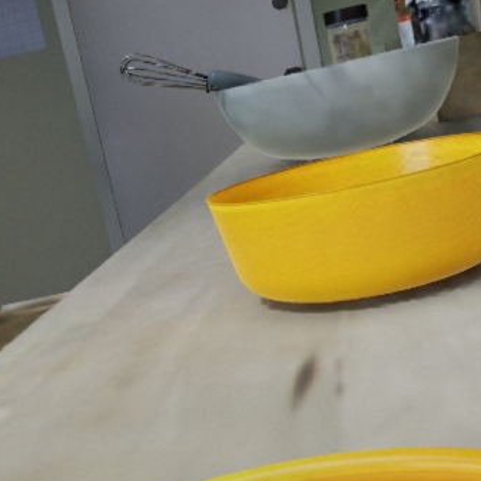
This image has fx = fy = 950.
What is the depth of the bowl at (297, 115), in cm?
51.6
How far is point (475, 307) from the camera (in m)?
0.192
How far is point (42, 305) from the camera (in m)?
0.581
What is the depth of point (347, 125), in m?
0.496
